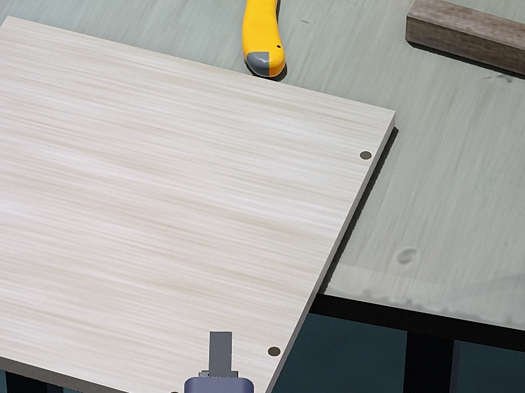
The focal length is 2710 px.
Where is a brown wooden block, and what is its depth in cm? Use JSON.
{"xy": [432, 21], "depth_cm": 228.3}
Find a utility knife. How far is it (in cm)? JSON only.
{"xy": [263, 56], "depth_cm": 227.5}
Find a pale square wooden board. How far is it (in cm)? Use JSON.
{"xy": [47, 236], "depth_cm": 213.8}
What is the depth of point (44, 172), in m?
2.186
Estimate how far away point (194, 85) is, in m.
2.252
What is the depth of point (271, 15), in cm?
231.0
